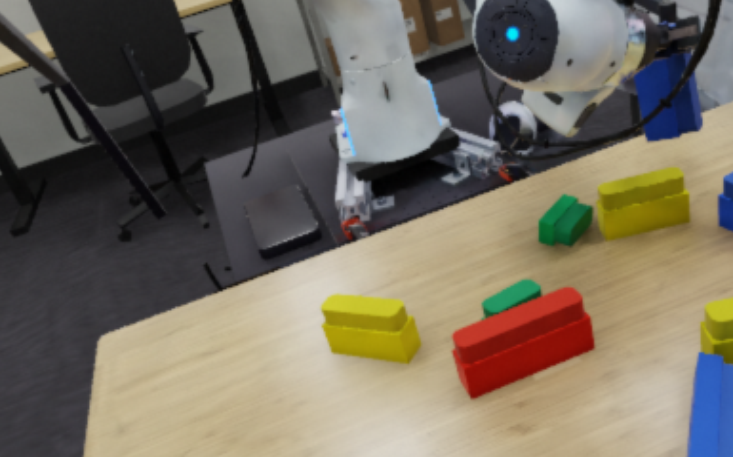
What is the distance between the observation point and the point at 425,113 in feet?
3.715

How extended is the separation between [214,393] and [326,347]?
127 millimetres

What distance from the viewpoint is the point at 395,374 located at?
721 mm

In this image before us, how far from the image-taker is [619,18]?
62.5 centimetres

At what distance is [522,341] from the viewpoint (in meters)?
0.648

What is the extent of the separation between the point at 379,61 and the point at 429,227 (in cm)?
26.6

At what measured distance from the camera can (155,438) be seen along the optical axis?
738 mm

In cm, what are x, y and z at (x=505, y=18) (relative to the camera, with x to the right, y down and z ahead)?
(10.6, -15.9, 56.1)

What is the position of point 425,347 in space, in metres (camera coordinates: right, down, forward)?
(0.061, 0.123, 0.745)

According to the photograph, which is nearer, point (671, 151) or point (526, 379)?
point (526, 379)

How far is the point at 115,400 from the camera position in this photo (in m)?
0.815

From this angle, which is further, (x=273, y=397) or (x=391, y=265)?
(x=391, y=265)

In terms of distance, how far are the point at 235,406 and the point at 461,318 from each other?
0.824 ft

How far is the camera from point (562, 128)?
2.321 ft

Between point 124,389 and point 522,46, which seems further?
point 124,389

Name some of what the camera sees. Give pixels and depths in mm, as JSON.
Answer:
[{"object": "flat black box", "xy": [284, 227], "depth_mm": 1145}, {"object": "red block", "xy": [492, 357], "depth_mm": 644}]

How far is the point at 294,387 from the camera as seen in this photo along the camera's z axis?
748 millimetres

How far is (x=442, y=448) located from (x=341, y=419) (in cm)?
11.2
